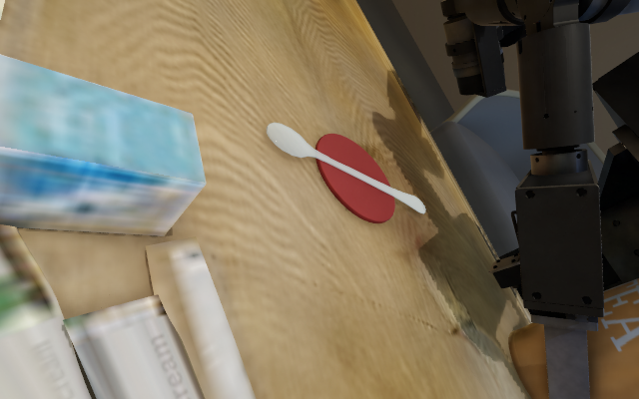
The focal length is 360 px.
The nearer to the camera, of the red round coaster seen at <365, 205> and the white straw sleeve seen at <228, 372>, is the white straw sleeve.
Taking the point at <162, 147> as the reference, the point at <572, 132> is farther away by 13cm.
The distance from the camera to the small light blue carton seen at <78, 176> is 11cm.
